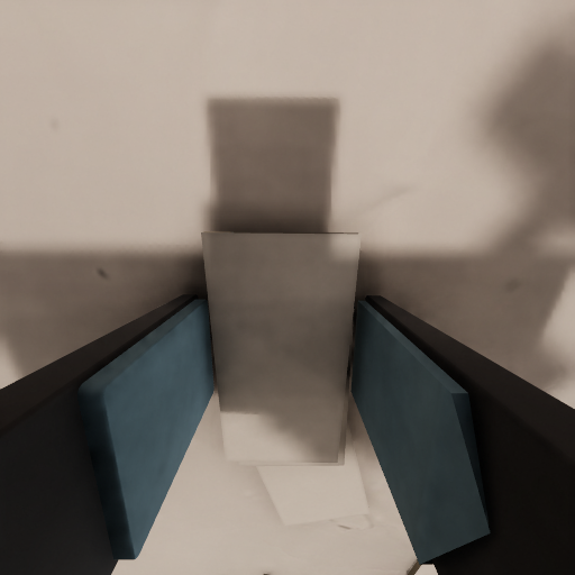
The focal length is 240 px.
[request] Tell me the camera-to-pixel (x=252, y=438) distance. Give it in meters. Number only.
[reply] 0.074
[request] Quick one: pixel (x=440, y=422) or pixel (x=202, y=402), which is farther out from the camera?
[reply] pixel (x=202, y=402)
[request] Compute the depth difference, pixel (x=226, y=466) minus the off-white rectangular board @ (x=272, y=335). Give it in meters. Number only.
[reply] 0.030
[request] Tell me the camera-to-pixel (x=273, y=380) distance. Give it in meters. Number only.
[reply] 0.067
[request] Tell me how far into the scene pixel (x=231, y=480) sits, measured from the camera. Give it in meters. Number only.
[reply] 0.095
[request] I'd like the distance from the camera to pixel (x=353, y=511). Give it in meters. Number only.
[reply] 0.097
